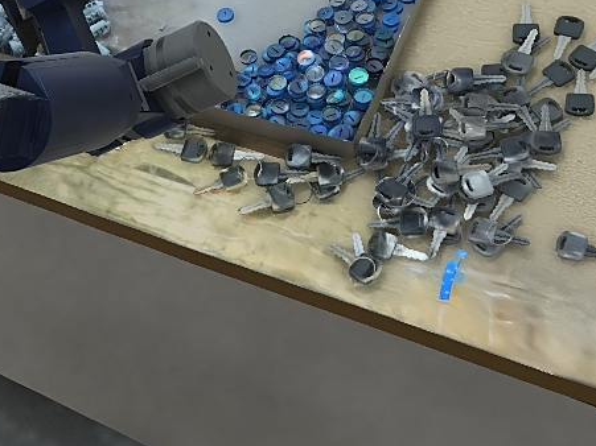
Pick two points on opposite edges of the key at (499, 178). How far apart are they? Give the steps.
Physical size ~ 5.5 cm
Opposite edges: (462, 188), (521, 173)
Apparent size = sqrt((521 - 462)**2 + (188 - 173)**2) = 61 px
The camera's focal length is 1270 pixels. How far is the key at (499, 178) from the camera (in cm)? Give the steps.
Depth = focal length * physical size / apparent size = 1270 * 5.5 / 61 = 114.5 cm
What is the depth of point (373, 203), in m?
1.135
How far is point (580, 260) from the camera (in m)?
1.073
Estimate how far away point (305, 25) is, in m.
1.276
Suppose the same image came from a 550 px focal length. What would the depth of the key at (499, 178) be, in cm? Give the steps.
Depth = focal length * physical size / apparent size = 550 * 5.5 / 61 = 49.6 cm
